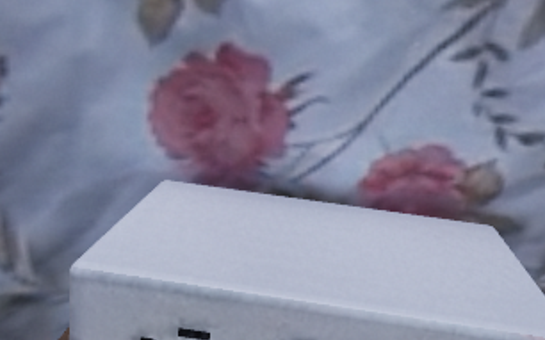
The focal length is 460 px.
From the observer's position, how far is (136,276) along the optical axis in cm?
13.2

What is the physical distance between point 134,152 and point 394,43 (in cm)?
11.4

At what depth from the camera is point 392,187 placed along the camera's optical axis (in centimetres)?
19.4

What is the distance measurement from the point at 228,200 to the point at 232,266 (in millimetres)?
47

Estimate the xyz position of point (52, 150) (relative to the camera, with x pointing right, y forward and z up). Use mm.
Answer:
(-81, 178, 8)

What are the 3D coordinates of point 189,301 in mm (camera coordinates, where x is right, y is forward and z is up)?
(-22, 131, -35)

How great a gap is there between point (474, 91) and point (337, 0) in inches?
2.51

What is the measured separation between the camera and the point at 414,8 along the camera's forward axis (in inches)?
6.31

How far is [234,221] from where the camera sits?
6.54 inches

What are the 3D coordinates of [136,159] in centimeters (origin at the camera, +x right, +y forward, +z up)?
(-5.6, 19.7, 0.5)

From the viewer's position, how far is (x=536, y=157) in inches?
6.90

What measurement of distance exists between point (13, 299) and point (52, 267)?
18 millimetres

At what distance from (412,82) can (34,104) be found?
13.9cm

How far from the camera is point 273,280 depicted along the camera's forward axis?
0.439 ft

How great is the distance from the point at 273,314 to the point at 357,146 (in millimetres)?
82

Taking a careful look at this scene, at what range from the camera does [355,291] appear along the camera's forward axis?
0.132m

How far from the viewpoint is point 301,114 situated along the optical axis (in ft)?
0.590

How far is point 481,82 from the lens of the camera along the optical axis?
0.169 meters
